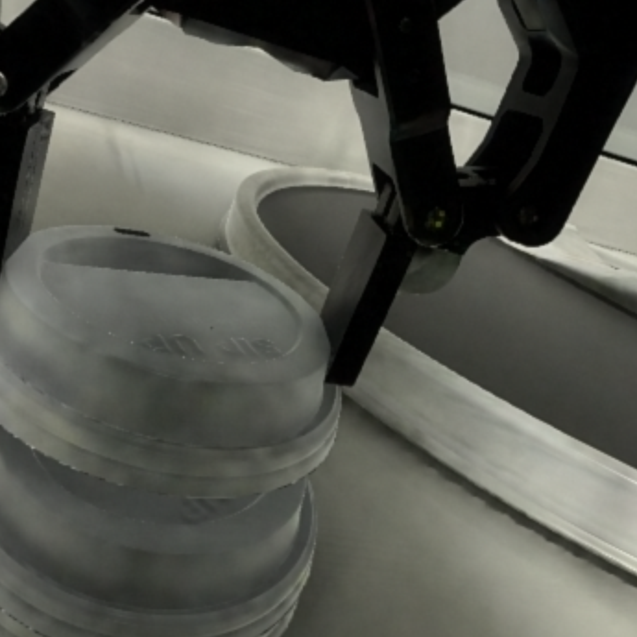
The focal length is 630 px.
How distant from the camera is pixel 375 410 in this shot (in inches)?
9.35

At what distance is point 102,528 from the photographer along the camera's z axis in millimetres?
119

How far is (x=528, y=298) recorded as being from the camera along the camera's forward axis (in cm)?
40.9

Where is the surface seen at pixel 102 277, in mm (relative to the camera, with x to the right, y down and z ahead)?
(-49, -10, 137)

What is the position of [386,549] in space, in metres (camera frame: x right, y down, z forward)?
(0.017, 0.062, 0.188)

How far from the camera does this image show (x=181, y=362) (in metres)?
0.12

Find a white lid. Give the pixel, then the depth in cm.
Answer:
(117,346), 11.1 cm

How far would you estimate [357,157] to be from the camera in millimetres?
680

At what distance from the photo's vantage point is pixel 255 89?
607mm

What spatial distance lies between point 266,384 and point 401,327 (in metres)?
0.17

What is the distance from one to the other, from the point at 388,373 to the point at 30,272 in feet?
0.47

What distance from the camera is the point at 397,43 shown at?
109mm

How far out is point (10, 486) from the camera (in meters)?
0.12
